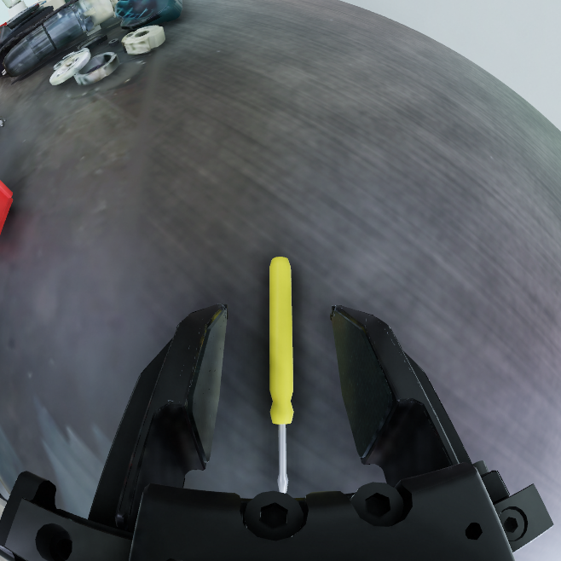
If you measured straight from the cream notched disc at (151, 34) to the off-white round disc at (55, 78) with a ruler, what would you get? 3.7 inches
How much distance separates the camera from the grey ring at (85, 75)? 6.1 inches
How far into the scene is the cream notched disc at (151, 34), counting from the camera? 6.7 inches
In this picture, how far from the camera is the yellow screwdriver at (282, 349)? 3.9 inches
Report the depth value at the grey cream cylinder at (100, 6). 7.0 inches
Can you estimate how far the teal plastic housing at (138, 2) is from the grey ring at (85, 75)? 5.5 inches
